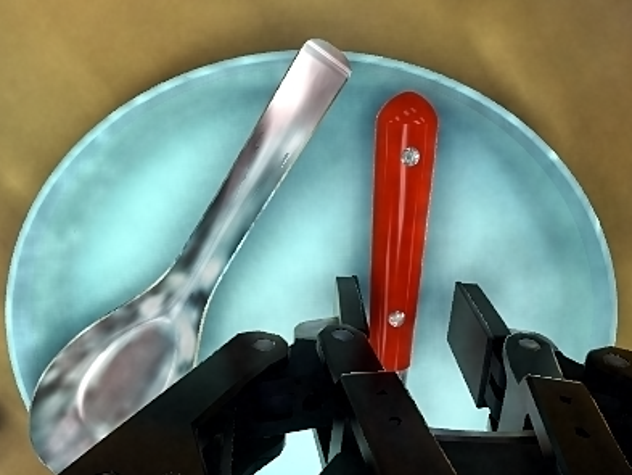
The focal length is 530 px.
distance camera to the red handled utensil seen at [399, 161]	5.8 inches
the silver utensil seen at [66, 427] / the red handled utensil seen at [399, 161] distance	5.4 inches
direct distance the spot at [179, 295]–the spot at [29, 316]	1.7 inches
